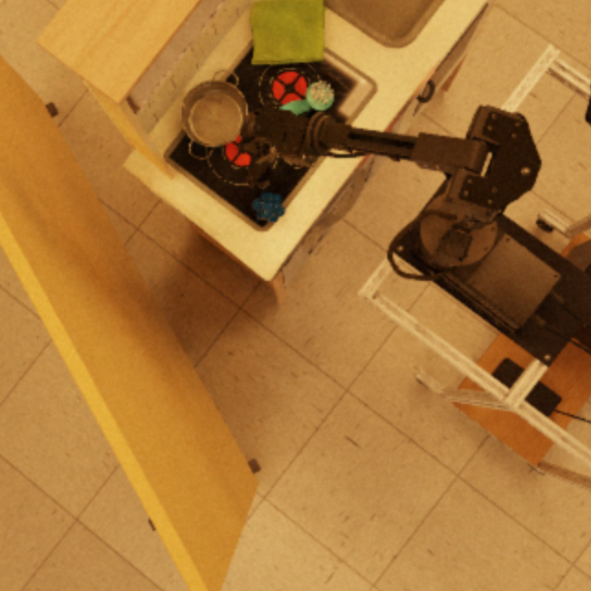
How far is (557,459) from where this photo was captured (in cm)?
184.0

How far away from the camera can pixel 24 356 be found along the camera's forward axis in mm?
1864

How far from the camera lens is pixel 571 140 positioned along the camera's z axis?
190.8cm

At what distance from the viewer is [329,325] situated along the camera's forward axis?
186.9cm

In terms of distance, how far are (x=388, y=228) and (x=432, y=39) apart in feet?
2.29

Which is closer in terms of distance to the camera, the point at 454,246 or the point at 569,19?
the point at 454,246

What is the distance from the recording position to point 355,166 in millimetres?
1211

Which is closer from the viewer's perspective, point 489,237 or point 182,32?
point 182,32

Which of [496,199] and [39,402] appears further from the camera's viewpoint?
[39,402]

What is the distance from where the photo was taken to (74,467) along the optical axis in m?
1.84

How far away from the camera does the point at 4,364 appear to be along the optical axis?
186.3 cm

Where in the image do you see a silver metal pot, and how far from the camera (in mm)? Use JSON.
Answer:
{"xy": [208, 123], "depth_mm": 1212}

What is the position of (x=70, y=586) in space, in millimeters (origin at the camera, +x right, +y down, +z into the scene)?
(-509, 660, 1814)

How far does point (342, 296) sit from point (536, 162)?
1.08 m

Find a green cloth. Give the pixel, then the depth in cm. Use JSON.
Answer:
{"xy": [287, 33], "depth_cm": 121.9}

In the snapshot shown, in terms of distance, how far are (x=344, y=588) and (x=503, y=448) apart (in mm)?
468

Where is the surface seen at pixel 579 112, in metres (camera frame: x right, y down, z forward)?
(0.639, -0.413, 1.914)

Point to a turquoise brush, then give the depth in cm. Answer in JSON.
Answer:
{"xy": [318, 94], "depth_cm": 119.1}

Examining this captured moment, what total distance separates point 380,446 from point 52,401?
29.83 inches

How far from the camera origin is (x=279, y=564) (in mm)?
1818
